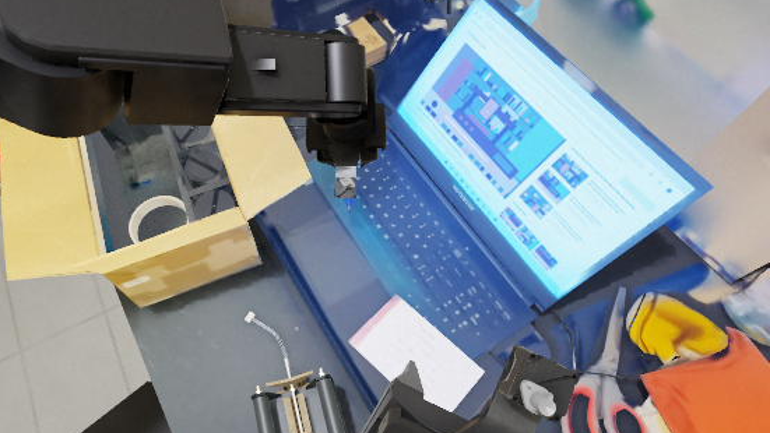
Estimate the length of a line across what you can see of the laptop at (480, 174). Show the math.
Physical span ≈ 42.8 cm
Opposite edges: (310, 300), (599, 87)
Apparent span = √((599 − 310)² + (300 − 87)²) = 359 px
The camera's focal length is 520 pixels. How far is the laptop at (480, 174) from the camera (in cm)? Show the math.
Distance = focal length × physical span ÷ apparent span = 520 × 42.8 ÷ 359 = 62.0 cm
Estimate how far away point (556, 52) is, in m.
0.614
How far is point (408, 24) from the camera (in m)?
0.895
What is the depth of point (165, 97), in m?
0.437
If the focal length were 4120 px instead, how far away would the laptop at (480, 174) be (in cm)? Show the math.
Distance = focal length × physical span ÷ apparent span = 4120 × 42.8 ÷ 359 = 491.2 cm
